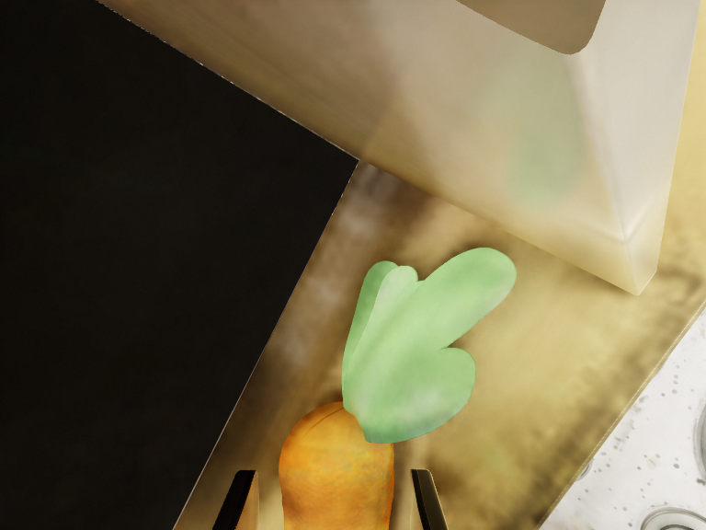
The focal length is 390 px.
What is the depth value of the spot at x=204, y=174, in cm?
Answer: 13.3
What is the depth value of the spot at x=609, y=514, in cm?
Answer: 29.9
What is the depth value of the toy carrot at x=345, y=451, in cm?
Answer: 11.8
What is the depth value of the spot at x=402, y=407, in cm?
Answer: 10.7
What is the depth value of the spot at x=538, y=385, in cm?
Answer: 12.2
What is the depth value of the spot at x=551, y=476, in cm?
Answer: 11.7
